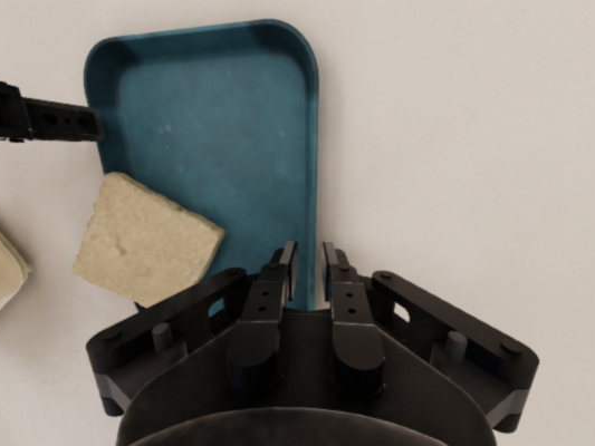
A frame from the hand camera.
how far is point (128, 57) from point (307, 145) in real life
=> roughly 0.142m
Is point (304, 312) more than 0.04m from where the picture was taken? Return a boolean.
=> true
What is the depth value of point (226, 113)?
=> Maybe 0.170m.
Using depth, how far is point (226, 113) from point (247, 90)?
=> It comes to 0.022m.
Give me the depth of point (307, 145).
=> Point (307, 145) sits about 0.161m away.
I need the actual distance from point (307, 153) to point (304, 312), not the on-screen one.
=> Close to 0.110m.
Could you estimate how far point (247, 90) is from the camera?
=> The camera is 0.162m from point (247, 90).
